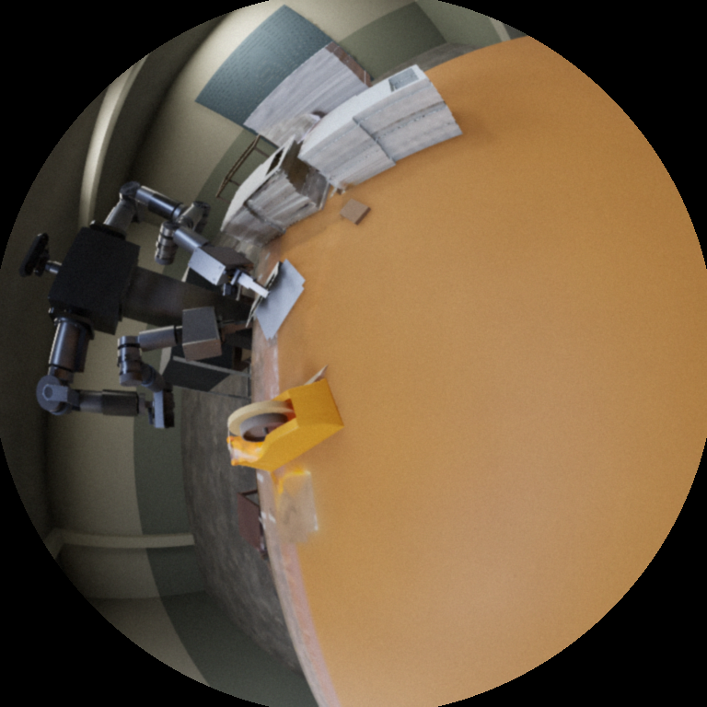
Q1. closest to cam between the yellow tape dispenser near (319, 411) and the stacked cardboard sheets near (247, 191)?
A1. The yellow tape dispenser.

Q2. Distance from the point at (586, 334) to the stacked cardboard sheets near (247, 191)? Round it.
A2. Around 70 cm.

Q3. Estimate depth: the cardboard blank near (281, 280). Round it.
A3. Around 54 cm.

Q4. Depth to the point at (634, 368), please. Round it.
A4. Around 13 cm.

